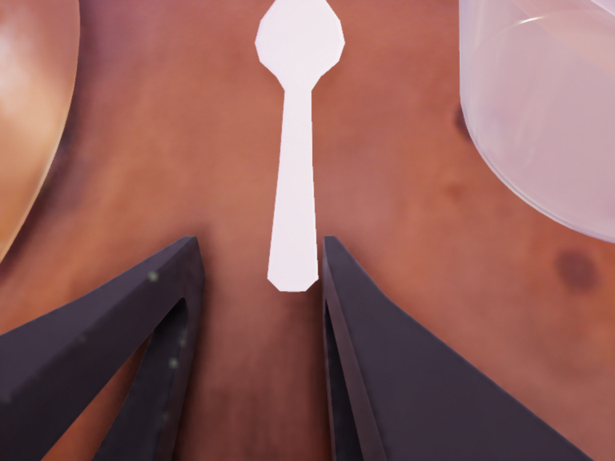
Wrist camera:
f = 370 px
Q: Quick one: pixel (159, 453) nearer the lens than pixel (37, 30)?
A: Yes
Q: Given 20 cm, is the white plastic spoon near (305, 44) nearer the camera than that?
A: Yes
Q: Could you check which is nearer to the camera, pixel (181, 245) or pixel (67, 6)?
A: Pixel (181, 245)
Q: Kindly provide the distance between pixel (181, 245) and pixel (143, 422). (Unit: cm)
A: 3.4 cm
Q: Camera-wise, pixel (38, 457) or pixel (61, 41), which is closer?
A: Pixel (38, 457)
Q: Calculate the distance from pixel (61, 41) to the white plastic spoon near (305, 44). (Unit: cm)
A: 7.2 cm
